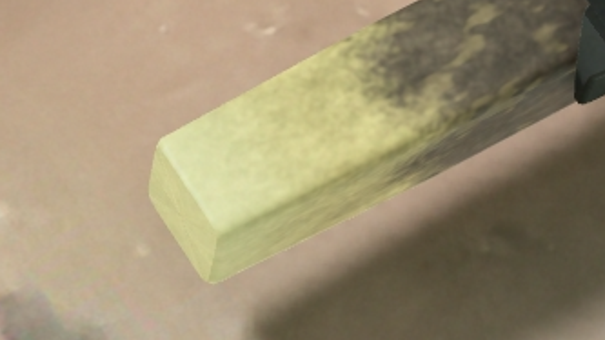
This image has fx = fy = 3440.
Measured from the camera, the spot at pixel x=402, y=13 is 102 cm away.
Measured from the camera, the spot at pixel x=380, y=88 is 100 cm away.
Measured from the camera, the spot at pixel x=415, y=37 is 101 cm away.
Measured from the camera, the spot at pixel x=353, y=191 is 101 cm away.
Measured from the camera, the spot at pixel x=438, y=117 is 100 cm away.
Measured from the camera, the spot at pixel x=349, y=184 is 100 cm away.
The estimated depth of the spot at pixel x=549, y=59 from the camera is 102 cm.
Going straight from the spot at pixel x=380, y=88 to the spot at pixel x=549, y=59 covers 5 cm.
